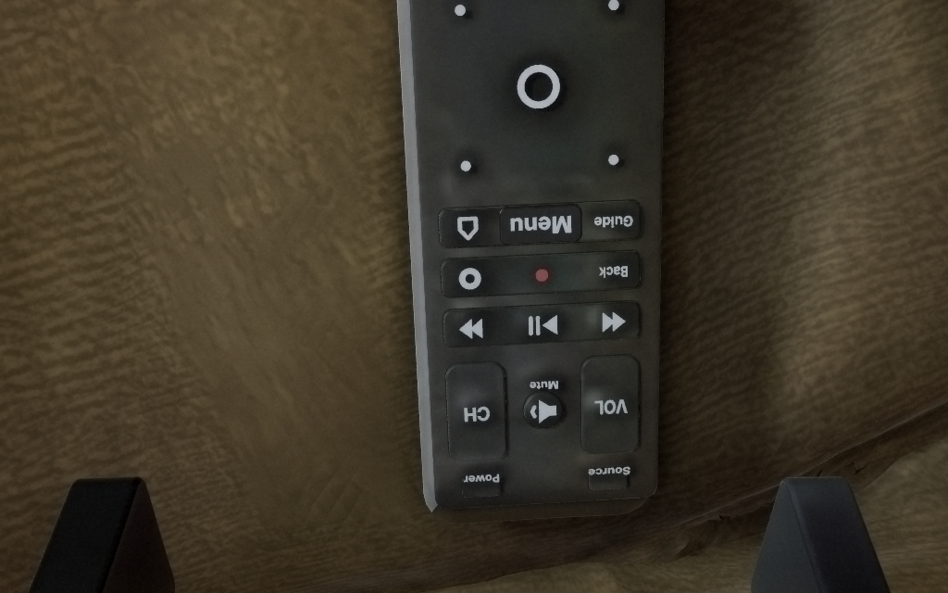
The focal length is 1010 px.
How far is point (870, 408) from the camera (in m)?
0.211
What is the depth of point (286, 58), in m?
0.190
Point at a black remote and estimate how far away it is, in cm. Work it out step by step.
Position in the image: (562, 390)
Opposite edges: (411, 262), (660, 262)
Span in the image = 660 - 411 = 249 px
Real span ≈ 4.5 cm
Depth = focal length * real span / span in the image = 1010 * 4.5 / 249 = 18.3 cm
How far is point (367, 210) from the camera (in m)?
0.193
